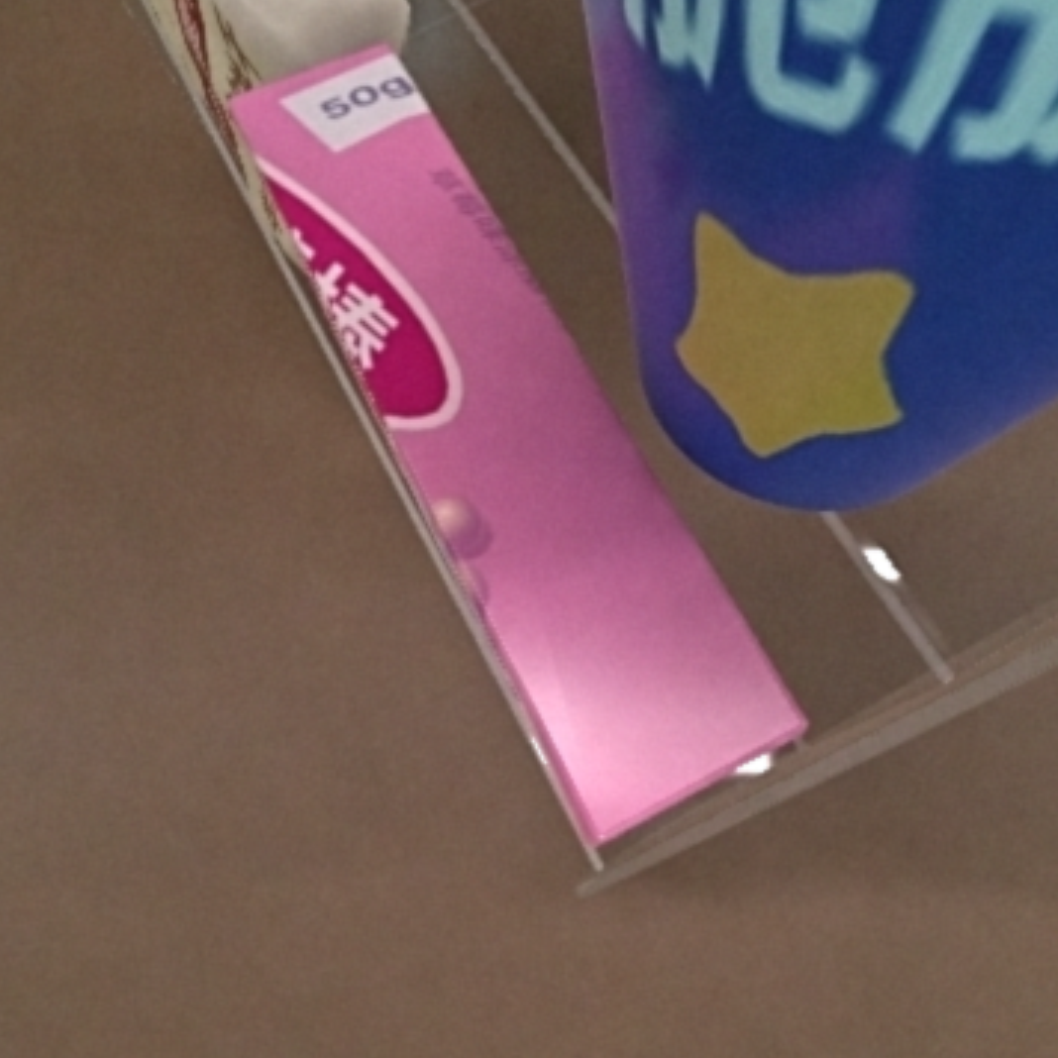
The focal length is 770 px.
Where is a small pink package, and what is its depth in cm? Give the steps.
Position in the image: (566, 533)
Edge pixels: (404, 475), (596, 379)
Size in pixels = √((596 - 404)² + (475 - 379)²) = 215 px
Real size ≈ 3.1 cm
Depth = focal length × real size / size in pixels = 770 × 3.1 / 215 = 11.1 cm
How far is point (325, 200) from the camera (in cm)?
12.6
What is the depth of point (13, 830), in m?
0.231
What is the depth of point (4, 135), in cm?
31.6
